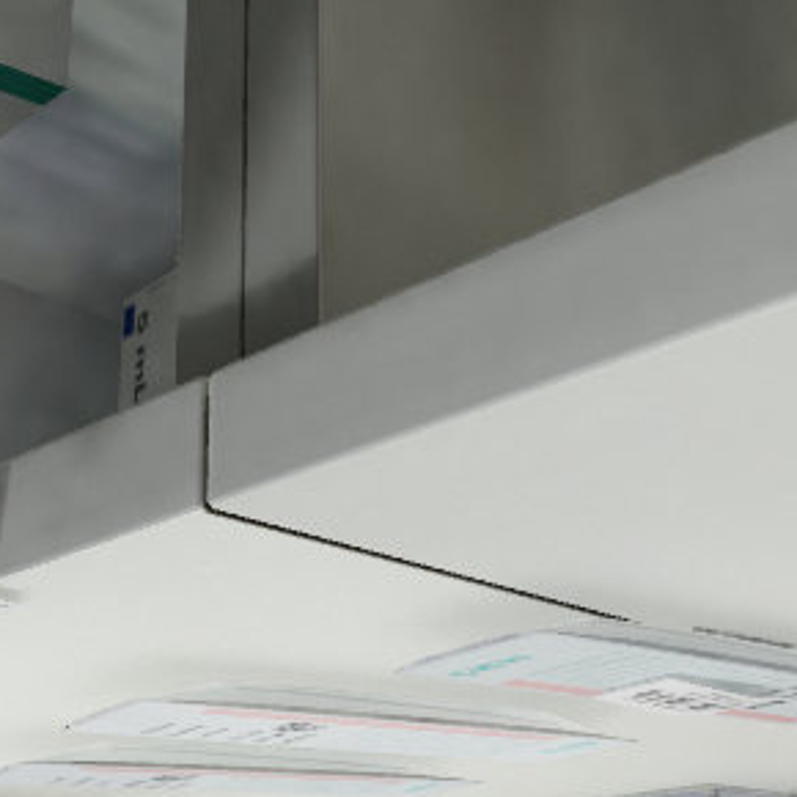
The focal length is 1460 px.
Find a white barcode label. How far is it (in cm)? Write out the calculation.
Pixel: (680, 696)
Edges: (590, 696), (749, 696)
Size in the image = 749 − 590 = 159 px
Real size ≈ 2.9 cm
Depth = focal length × real size ÷ size in the image = 1460 × 2.9 ÷ 159 = 26.6 cm
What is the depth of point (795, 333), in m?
0.144
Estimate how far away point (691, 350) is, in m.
0.147
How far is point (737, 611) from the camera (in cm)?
25.4
